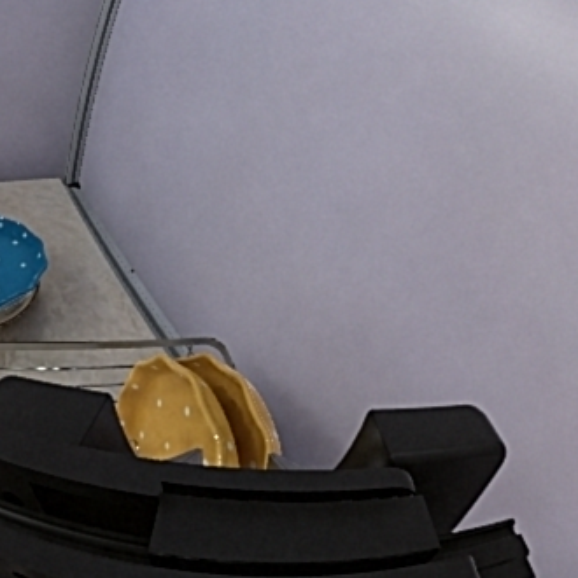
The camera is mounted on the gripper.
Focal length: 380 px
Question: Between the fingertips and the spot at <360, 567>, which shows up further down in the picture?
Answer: The spot at <360, 567> is further down in the picture.

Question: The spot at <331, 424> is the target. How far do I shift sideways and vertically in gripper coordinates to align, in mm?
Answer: To center the spot at <331, 424> on the tool axis, the gripper moves 100 millimetres to the right and 187 millimetres down.

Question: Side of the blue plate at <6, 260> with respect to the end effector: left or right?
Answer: The blue plate at <6, 260> is positioned to the gripper's left.

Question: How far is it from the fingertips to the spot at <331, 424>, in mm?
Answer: The straight-line distance between the gripper tips and the spot at <331, 424> is 296 millimetres.

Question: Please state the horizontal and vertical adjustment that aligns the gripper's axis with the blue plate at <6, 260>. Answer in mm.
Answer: The sideways and vertical offset from the gripper's axis to the blue plate at <6, 260> is 315 millimetres to the left and 19 millimetres down.

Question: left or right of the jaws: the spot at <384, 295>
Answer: Compared with the jaws, the spot at <384, 295> is off to the right.

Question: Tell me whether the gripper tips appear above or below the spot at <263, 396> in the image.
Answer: In the image, the gripper tips are below the spot at <263, 396>.

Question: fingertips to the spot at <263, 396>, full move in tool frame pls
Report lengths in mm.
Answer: The fingertips will meet the spot at <263, 396> after a gripper-frame move of 22 millimetres to the right, 207 millimetres down and 280 millimetres forward.

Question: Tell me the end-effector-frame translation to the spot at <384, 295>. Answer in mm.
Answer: Measured from the fingertips in the gripper's frame, the spot at <384, 295> lies 129 millimetres to the right, 18 millimetres down and 202 millimetres forward.

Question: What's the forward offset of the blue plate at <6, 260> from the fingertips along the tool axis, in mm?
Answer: Along the gripper's pointing direction, the blue plate at <6, 260> lies ahead of the fingertips by 282 millimetres.

